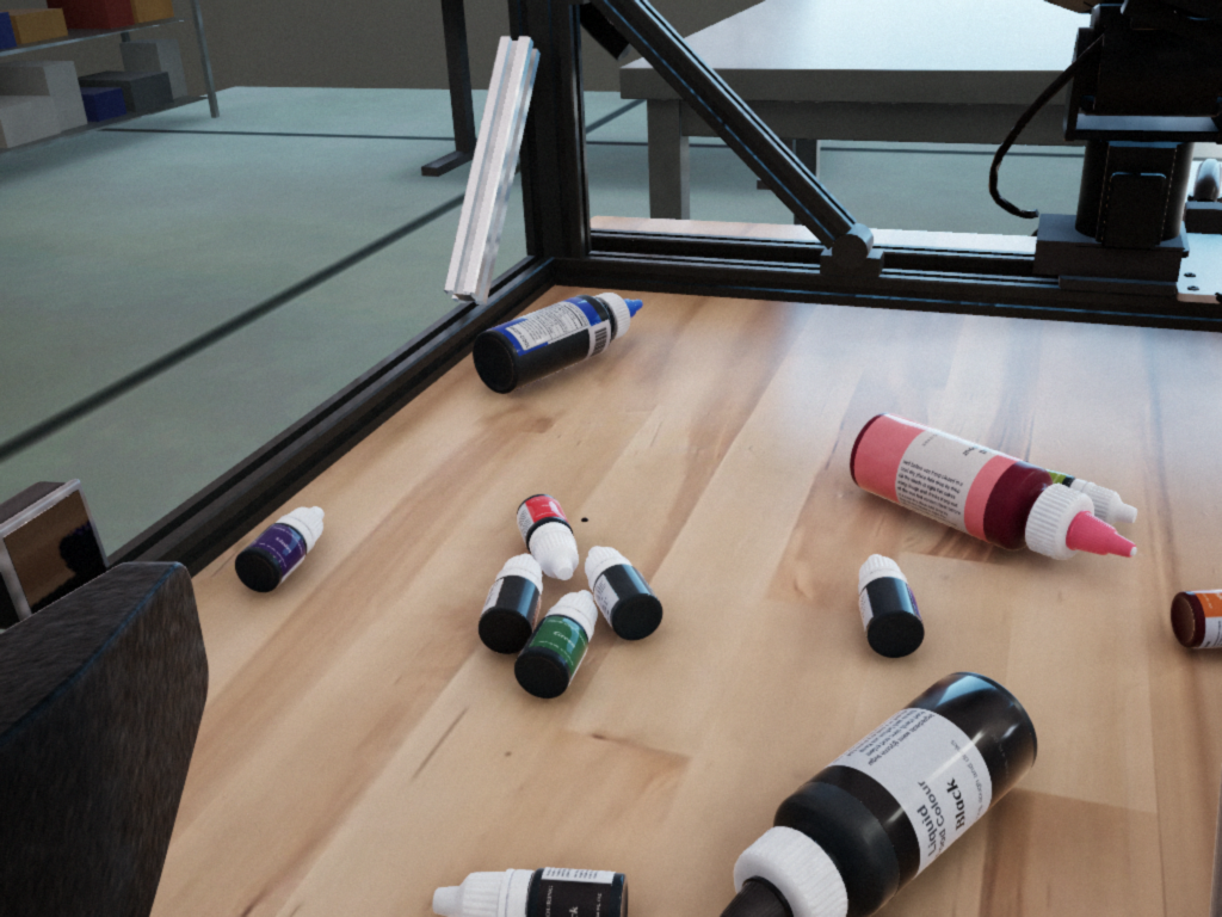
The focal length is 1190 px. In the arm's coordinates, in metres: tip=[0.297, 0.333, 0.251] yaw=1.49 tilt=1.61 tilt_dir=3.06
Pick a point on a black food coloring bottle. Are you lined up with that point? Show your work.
Black food coloring bottle: at (925, 754)
Where the gripper would land if lowered vertically: below the picture
Gap right in the picture ≈ 0.064 m
Gap up in the picture ≈ 0.185 m
Picture right, in the arm's axes = (cos(yaw), sin(yaw)) = (cos(1.49), sin(1.49)) = (0.081, 0.997)
Picture up, in the arm's axes = (-sin(yaw), cos(yaw)) = (-0.997, 0.081)
Move = gap right × picture right + gap up × picture up = 0.064 × (0.081, 0.997) + 0.185 × (-0.997, 0.081) = (-0.179, 0.079) m
Target = tip + move = (0.297, 0.333) + (-0.179, 0.079) = (0.118, 0.412) m
Distance to move = √((-0.179)² + 0.079²) = 0.196 m
Lined up (within 0.02 m)? 0.196 ≥ 0.02, so no
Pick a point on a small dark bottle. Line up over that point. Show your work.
Small dark bottle: at (621, 595)
Where the gripper would land if lowered vertically: below the picture
Gap right in the picture ≈ -0.016 m
Gap up in the picture ≈ 0.292 m
Picture right, in the arm's axes = (cos(yaw), sin(yaw)) = (cos(1.49), sin(1.49)) = (0.081, 0.997)
Picture up, in the arm's axes = (-sin(yaw), cos(yaw)) = (-0.997, 0.081)
Move = gap right × picture right + gap up × picture up = -0.016 × (0.081, 0.997) + 0.292 × (-0.997, 0.081) = (-0.292, 0.008) m
Target = tip + move = (0.297, 0.333) + (-0.292, 0.008) = (0.005, 0.341) m
Distance to move = √((-0.292)² + 0.008²) = 0.292 m
Lined up before moving (within 0.02 m)? 0.292 ≥ 0.02, so no
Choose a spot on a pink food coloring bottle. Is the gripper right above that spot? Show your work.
Pink food coloring bottle: at (989, 484)
Where the gripper would land if lowered vertically: below the picture
Gap right in the picture ≈ 0.127 m
Gap up in the picture ≈ 0.344 m
Picture right, in the arm's axes = (cos(yaw), sin(yaw)) = (cos(1.49), sin(1.49)) = (0.081, 0.997)
Picture up, in the arm's axes = (-sin(yaw), cos(yaw)) = (-0.997, 0.081)
Move = gap right × picture right + gap up × picture up = 0.127 × (0.081, 0.997) + 0.344 × (-0.997, 0.081) = (-0.333, 0.154) m
Target = tip + move = (0.297, 0.333) + (-0.333, 0.154) = (-0.036, 0.487) m
Distance to move = √((-0.333)² + 0.154²) = 0.367 m
Lined up (within 0.02 m)? 0.367 ≥ 0.02, so no
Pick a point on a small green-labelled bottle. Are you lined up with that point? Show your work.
Small green-labelled bottle: at (544, 668)
Where the gripper would land if lowered vertically: below the picture
Gap right in the picture ≈ -0.042 m
Gap up in the picture ≈ 0.258 m
Picture right, in the arm's axes = (cos(yaw), sin(yaw)) = (cos(1.49), sin(1.49)) = (0.081, 0.997)
Picture up, in the arm's axes = (-sin(yaw), cos(yaw)) = (-0.997, 0.081)
Move = gap right × picture right + gap up × picture up = -0.042 × (0.081, 0.997) + 0.258 × (-0.997, 0.081) = (-0.261, -0.021) m
Target = tip + move = (0.297, 0.333) + (-0.261, -0.021) = (0.036, 0.312) m
Distance to move = √((-0.261)² + (-0.021)²) = 0.262 m
Lined up (within 0.02 m)? 0.262 ≥ 0.02, so no
